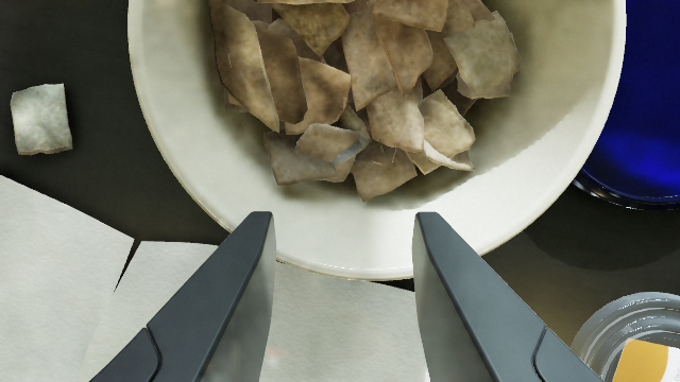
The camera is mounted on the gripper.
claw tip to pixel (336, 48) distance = 68 mm.
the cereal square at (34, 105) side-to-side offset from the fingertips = 107 mm left.
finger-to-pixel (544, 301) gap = 128 mm.
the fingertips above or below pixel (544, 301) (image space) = Above.
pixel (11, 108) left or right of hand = Left.
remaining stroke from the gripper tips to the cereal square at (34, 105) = 85 mm.
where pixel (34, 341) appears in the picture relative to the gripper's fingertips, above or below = Below.
